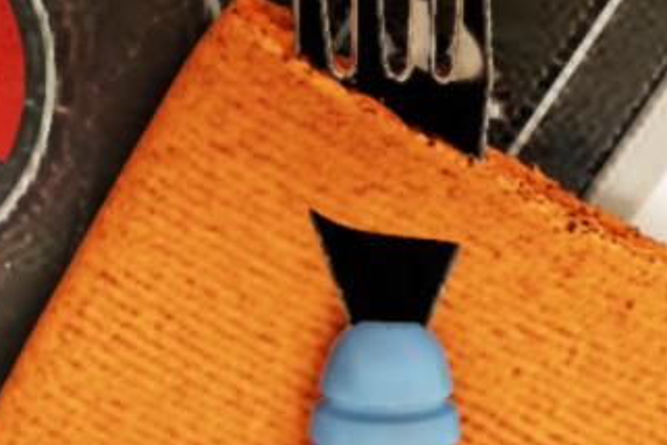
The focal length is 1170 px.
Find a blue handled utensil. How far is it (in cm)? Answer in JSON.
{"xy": [370, 373], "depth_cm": 14.6}
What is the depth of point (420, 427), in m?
0.146
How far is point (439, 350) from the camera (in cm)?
14.9
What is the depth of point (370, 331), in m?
0.148
